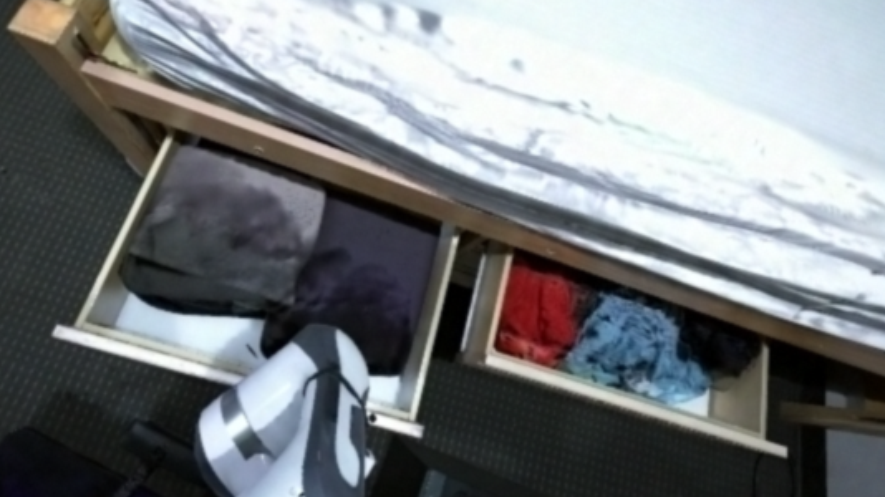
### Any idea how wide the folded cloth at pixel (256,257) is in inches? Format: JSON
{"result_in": 12.4}

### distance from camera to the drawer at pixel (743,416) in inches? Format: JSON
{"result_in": 41.7}

